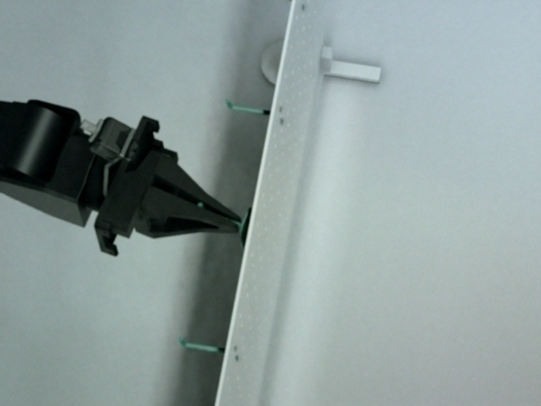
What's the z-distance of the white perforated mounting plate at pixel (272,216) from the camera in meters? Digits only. 2.42
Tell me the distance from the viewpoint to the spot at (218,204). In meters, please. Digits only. 2.30
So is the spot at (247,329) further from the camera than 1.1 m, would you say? Yes.
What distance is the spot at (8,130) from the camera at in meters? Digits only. 2.33
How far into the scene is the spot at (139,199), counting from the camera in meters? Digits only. 2.29
